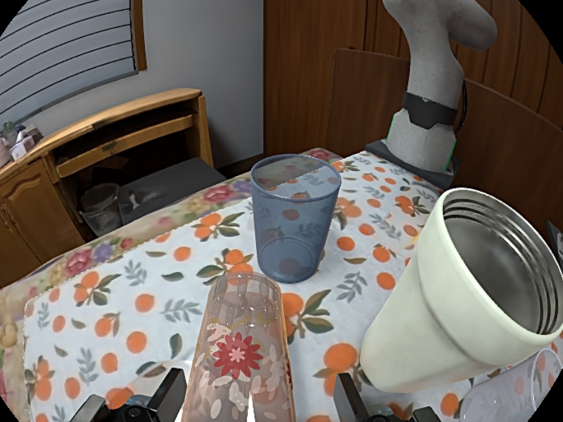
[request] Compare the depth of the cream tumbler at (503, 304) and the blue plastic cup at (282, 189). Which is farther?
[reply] The blue plastic cup is farther.
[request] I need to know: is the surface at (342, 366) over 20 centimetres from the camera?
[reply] No.
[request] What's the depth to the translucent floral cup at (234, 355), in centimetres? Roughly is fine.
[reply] Approximately 10 centimetres.
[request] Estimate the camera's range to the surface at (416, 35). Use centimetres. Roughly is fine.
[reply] 26 centimetres from the camera.
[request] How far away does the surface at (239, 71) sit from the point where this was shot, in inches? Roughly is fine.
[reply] I'd say 60 inches.
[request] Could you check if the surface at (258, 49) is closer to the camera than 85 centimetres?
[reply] No.
